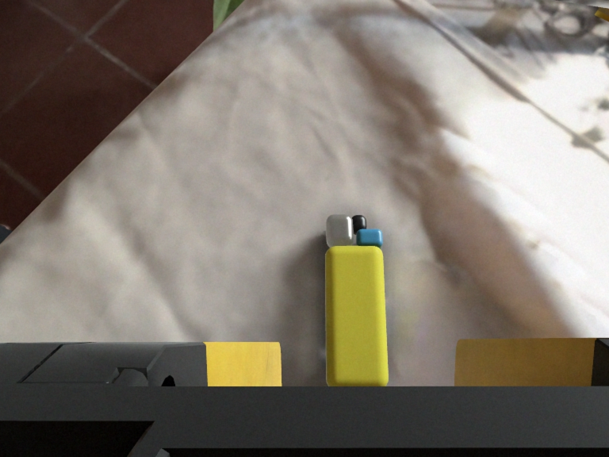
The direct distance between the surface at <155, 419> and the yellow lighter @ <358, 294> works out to 13.5 cm.
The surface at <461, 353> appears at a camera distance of 11.4 cm.
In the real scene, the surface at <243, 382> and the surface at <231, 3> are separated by 60.0 cm, point to point.
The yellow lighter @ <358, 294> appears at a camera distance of 16.7 cm.
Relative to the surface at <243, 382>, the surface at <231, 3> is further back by 51.6 cm.
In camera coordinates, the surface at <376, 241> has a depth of 17.3 cm.
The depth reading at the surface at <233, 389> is 3.9 cm.
